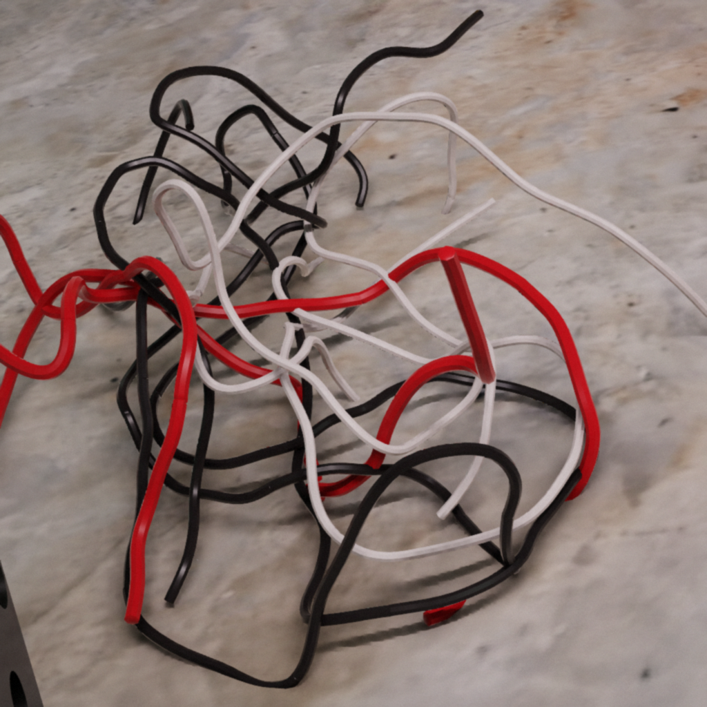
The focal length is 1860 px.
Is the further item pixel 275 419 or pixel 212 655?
pixel 275 419

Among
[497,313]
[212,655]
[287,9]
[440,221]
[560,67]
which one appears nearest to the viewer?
[212,655]

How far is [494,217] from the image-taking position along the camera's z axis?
17.20 inches

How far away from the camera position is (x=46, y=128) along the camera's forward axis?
20.32 inches

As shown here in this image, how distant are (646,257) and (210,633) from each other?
11.4cm

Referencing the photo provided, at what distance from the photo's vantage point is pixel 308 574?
355 mm

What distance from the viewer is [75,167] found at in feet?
1.627

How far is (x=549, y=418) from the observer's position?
37.6 cm

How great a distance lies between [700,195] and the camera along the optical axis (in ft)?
1.400

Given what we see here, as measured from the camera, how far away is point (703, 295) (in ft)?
1.303

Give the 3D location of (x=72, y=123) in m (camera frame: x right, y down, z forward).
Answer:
(-0.078, -0.064, 0.515)

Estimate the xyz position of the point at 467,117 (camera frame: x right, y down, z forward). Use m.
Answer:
(0.029, -0.060, 0.475)

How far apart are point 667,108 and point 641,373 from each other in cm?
10.2

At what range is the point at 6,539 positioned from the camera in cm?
38.1

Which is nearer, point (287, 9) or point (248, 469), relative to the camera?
point (248, 469)

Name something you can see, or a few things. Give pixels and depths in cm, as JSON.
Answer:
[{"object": "black cable", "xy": [460, 449], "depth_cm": 30.3}, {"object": "red cable", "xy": [134, 607], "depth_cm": 34.0}, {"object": "white cable", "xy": [222, 246], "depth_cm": 38.6}]

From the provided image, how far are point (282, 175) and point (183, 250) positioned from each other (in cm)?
10.3

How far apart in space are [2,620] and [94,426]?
0.215 meters
